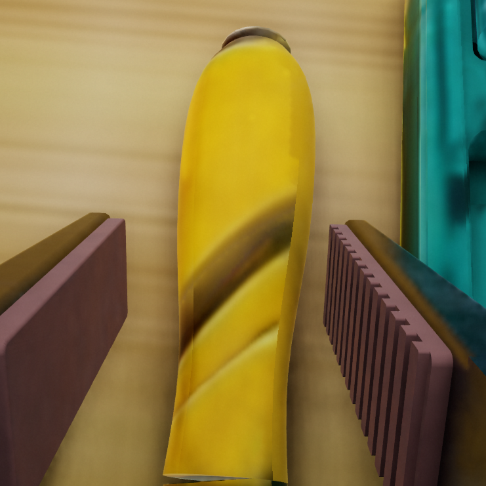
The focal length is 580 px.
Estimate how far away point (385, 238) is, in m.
0.092
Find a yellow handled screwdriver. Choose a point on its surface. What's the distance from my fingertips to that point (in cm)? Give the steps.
Where the fingertips would meet: at (226, 270), depth ~ 10.9 cm
Yellow handled screwdriver: at (251, 290), depth ~ 10.2 cm
Forward = object depth - fingertip depth = 10.2 - 10.9 = -0.7 cm
Right of the fingertips ~ 0.5 cm
Down from the fingertips ~ 0.3 cm
Distance = sqrt(forward**2 + right**2 + down**2) = sqrt((-0.7)**2 + 0.5**2 + 0.3**2) = 0.9 cm
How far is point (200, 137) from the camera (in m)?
0.116
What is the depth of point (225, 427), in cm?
9.3
